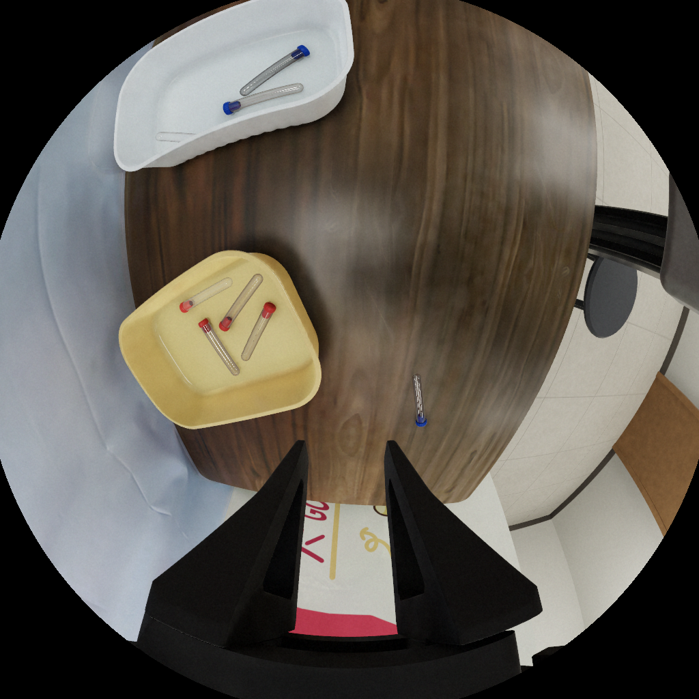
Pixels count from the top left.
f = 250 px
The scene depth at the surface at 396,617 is 5.4 cm.
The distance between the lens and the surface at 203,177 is 19.2 cm.
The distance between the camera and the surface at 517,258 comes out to 21.9 cm.
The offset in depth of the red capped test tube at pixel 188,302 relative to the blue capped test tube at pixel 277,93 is 10.4 cm.
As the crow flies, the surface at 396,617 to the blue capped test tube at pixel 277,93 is 36.1 cm.
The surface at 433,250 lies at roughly 22.5 cm from the camera.
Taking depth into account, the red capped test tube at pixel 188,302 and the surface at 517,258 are 37.1 cm apart.
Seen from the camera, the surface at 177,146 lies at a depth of 12.5 cm.
